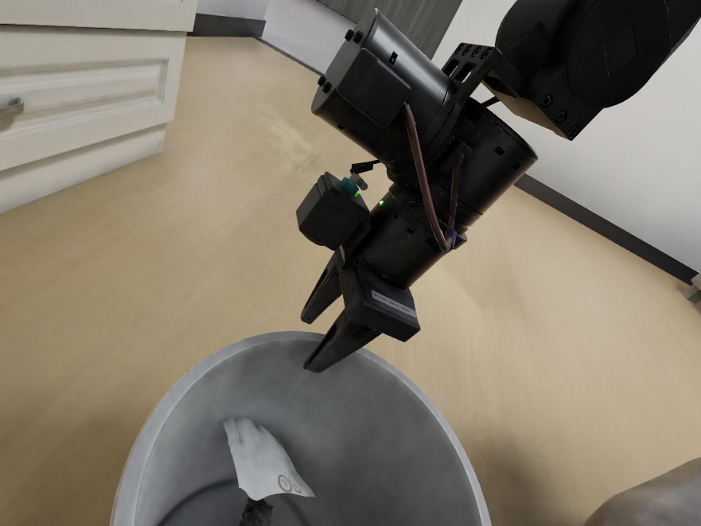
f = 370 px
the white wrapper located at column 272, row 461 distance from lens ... 0.318 meters
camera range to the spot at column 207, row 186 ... 0.827 meters
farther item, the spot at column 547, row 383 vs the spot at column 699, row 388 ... the spot at column 699, row 388
